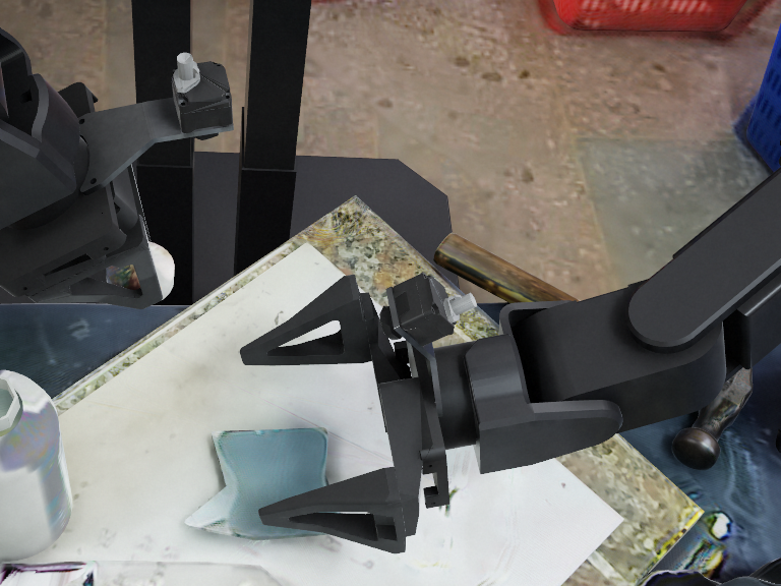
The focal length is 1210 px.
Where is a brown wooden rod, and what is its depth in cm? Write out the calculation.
Pixel: (502, 277)
Opposite edges: (497, 296), (514, 264)
Size in pixels = √((514 − 497)² + (296 − 264)²) = 36 px
Real size ≈ 2.7 cm
Distance from the camera = focal length × real size / size in pixels = 1210 × 2.7 / 36 = 90.8 cm
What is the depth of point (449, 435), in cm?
65.2
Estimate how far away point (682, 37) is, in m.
2.214
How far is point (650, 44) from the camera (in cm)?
219.0
